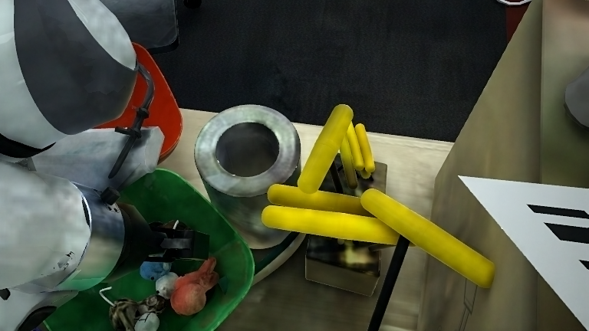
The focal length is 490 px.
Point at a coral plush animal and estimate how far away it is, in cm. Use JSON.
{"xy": [183, 298], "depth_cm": 53.3}
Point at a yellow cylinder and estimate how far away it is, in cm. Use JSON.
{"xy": [301, 221], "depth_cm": 39.1}
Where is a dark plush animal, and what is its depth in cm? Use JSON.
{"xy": [132, 310], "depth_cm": 52.6}
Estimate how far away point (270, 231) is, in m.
0.554
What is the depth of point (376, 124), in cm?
171.5
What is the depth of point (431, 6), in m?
1.968
